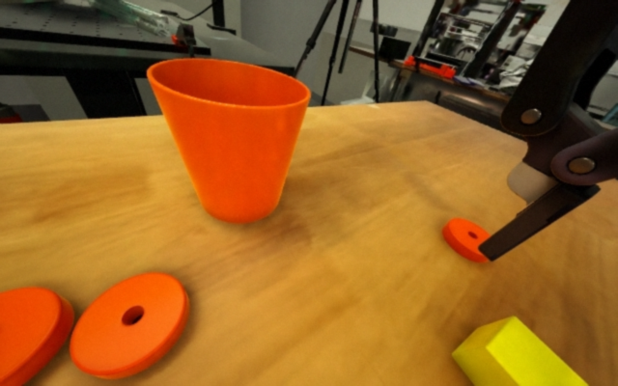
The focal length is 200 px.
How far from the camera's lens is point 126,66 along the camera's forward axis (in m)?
0.268

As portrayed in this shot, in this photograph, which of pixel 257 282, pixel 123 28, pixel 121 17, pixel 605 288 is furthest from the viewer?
pixel 121 17

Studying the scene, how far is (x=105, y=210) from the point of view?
128 mm

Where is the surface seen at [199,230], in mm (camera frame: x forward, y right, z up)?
(130, -70, -24)

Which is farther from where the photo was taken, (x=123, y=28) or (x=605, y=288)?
(x=123, y=28)

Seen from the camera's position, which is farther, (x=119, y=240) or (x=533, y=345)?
(x=119, y=240)

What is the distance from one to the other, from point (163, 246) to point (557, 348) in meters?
0.235

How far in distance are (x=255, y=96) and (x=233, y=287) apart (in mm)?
123

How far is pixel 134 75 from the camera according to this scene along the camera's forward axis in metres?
0.319

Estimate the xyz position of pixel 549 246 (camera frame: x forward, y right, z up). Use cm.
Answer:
(18.6, 22.1, -4.9)

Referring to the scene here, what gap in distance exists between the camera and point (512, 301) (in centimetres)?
13.4

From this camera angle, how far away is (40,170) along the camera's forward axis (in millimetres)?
142

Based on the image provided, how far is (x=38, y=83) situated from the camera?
3.630 feet

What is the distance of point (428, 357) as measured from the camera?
0.331 feet

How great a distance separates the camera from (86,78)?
0.284 metres

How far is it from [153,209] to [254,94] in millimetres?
104

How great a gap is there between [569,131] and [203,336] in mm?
154
